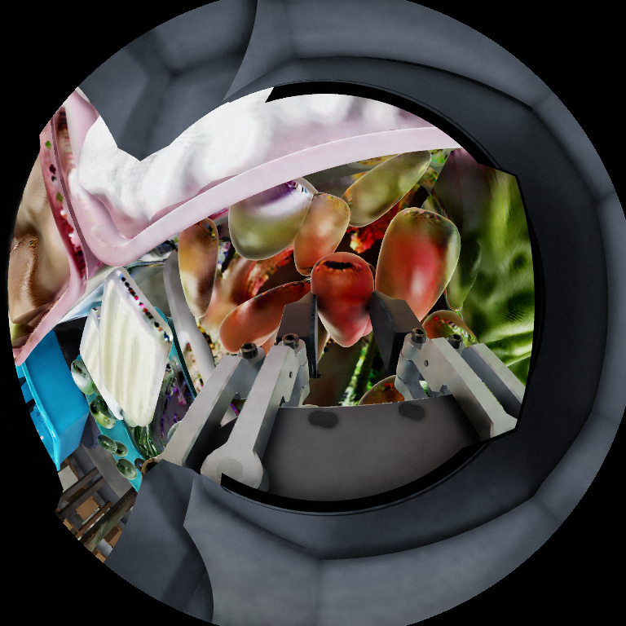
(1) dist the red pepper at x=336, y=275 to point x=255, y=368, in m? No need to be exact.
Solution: ~0.06 m
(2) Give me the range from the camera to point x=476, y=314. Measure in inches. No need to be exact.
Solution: ~5 in
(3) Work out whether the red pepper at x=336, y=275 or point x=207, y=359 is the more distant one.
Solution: Point x=207, y=359
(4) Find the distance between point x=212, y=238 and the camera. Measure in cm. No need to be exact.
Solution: ~14 cm
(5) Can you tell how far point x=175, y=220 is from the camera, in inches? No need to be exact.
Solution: ~3 in
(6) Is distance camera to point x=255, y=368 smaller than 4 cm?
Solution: No
